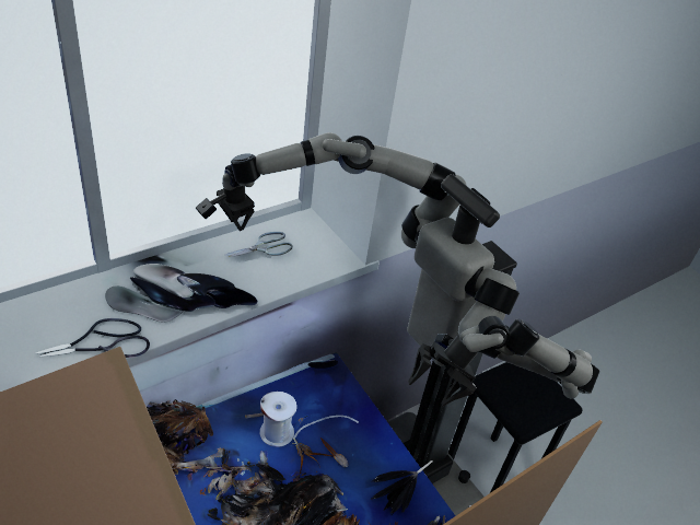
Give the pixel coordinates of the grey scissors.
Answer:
[233, 254]

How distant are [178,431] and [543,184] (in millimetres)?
1492

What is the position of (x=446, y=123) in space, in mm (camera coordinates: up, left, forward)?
(393, -273, 2010)

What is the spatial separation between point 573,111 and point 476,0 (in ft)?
2.369

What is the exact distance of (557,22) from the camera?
2015 mm

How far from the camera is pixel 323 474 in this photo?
74.03 inches

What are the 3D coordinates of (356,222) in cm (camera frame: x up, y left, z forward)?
(12.2, -1.8, 217.9)

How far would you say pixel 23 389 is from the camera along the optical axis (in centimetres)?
135.9

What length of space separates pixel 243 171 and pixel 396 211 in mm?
559

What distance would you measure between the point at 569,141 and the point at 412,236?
33.86 inches

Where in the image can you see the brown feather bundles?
[177,429]

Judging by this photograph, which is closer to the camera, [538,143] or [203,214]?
[203,214]

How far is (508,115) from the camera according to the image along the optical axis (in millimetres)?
2154

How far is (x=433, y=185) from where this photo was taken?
1.812 meters

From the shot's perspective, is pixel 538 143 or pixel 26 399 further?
pixel 538 143

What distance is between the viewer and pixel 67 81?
164.9cm

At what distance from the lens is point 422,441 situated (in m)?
2.476

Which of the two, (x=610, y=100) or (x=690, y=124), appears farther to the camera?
(x=690, y=124)

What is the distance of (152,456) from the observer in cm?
128.5
